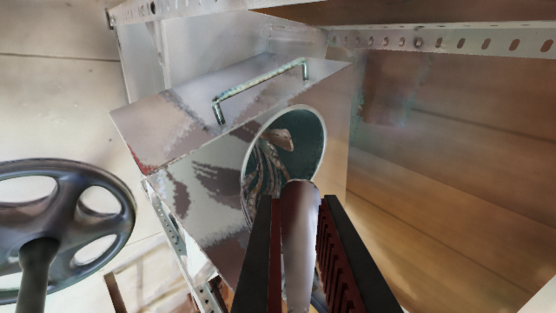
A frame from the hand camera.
Operator: What lateral offset do the fingertips have to make up to be aligned with the metal utensil located at (x=244, y=208)?
Robot: left by 3.3 centimeters
Operator: the cutlery holder box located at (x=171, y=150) less than 5.2 centimeters from the end effector fingertips
True or false?
Robot: false
Operator: tcp to the metal utensil located at (x=244, y=208) along the approach axis, how far
Robot: 6.4 centimeters
